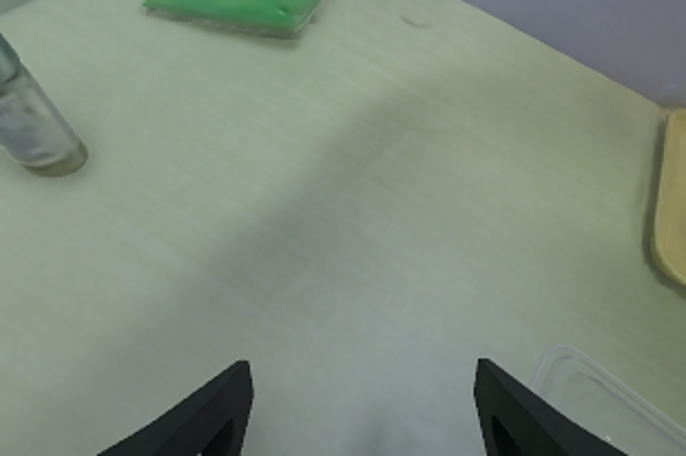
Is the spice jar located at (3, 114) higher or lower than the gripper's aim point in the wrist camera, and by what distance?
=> Up: 0.068 metres
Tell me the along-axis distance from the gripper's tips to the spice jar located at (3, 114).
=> 0.111 metres
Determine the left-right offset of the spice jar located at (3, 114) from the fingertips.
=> Left: 0.188 metres
